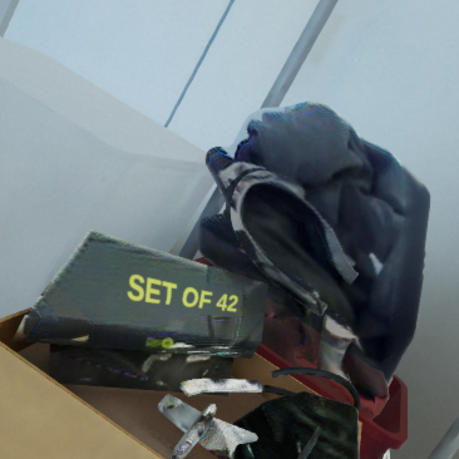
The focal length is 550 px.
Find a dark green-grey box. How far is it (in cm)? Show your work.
Pixel: (162, 296)
Opposite edges: (122, 388), (164, 252)
Size in pixels = √((164 - 122)² + (388 - 252)²) = 142 px
True size ≈ 14.1 cm
Depth = focal length × true size / size in pixels = 550 × 14.1 / 142 = 54.6 cm
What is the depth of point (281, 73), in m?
0.850
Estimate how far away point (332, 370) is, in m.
0.639
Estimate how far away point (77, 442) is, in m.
0.374
